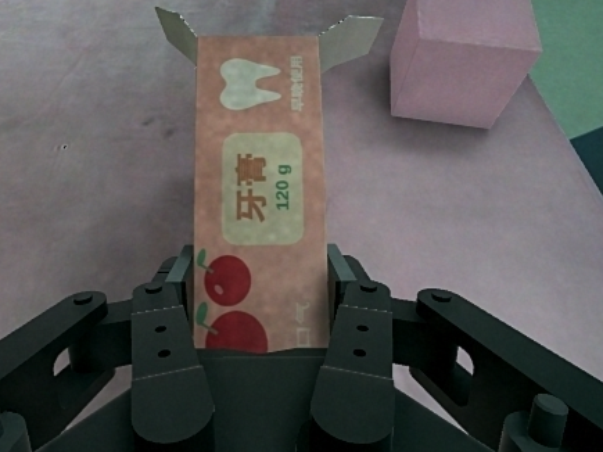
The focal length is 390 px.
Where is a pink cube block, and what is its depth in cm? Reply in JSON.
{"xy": [441, 39], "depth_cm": 22.9}
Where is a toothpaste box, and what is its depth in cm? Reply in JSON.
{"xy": [282, 146], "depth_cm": 13.8}
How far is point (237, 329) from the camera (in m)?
0.13
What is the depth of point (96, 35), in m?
0.35
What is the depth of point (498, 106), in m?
0.26
